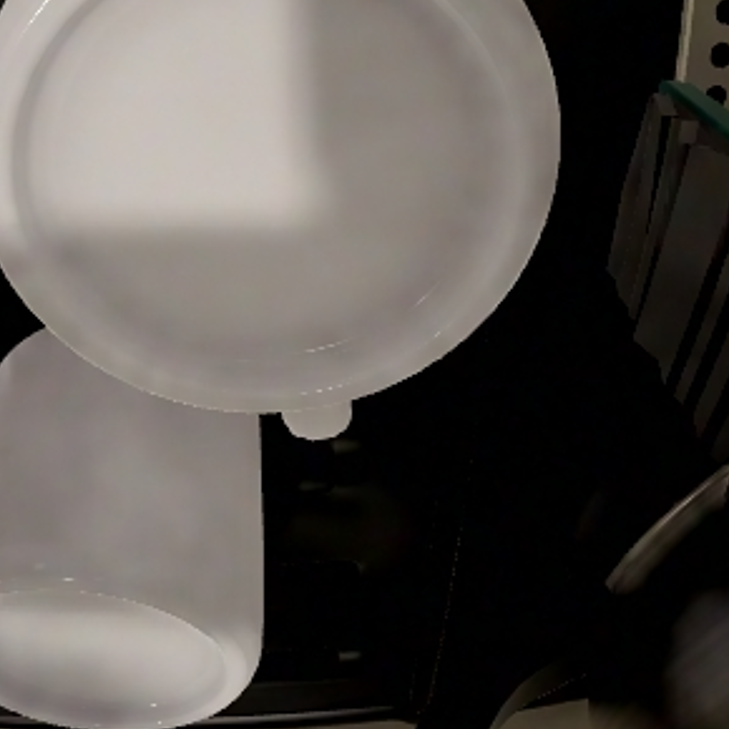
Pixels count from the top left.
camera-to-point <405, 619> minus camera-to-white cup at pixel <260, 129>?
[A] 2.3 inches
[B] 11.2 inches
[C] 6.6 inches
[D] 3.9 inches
C
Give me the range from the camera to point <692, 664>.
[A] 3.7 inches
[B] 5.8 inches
B
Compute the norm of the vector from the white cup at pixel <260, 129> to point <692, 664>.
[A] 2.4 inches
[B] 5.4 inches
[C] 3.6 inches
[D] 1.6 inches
B
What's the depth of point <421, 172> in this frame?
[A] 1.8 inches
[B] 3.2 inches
B
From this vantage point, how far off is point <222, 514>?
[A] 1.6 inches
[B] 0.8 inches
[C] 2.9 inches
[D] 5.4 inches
D
